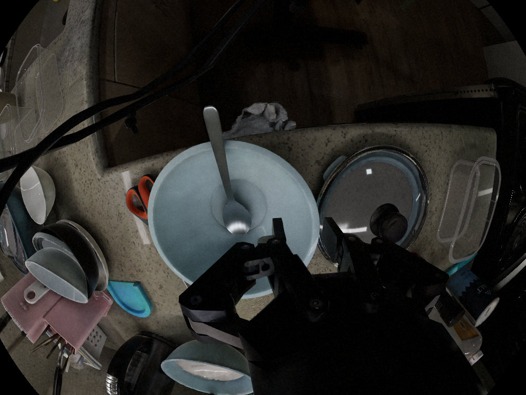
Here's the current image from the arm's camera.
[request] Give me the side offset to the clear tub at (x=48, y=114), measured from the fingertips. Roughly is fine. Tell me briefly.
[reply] 41 cm to the left or so.
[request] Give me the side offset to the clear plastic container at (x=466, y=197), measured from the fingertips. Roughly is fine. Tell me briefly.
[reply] 28 cm to the right or so.
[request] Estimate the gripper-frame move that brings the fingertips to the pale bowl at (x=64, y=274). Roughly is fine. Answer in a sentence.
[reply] Shift 36 cm to the left, 11 cm down and 1 cm forward.
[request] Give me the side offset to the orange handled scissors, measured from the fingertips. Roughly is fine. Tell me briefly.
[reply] 21 cm to the left or so.
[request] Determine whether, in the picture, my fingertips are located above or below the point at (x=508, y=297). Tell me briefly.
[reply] The fingertips appear above the point at (x=508, y=297) in the picture.
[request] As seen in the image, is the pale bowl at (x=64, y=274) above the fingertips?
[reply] No.
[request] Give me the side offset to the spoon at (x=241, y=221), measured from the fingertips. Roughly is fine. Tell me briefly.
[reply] 6 cm to the left or so.
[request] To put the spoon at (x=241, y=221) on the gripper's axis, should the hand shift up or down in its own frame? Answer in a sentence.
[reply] You'd move down.
